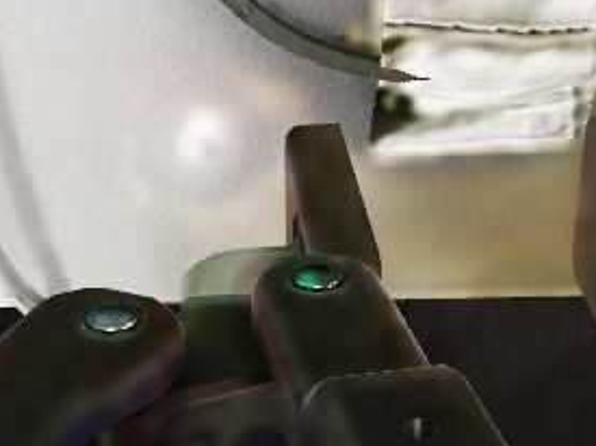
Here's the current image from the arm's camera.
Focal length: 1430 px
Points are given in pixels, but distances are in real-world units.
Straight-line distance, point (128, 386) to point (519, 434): 30.9 centimetres.
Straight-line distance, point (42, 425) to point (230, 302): 3.1 centimetres.
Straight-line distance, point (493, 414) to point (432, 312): 5.7 centimetres.
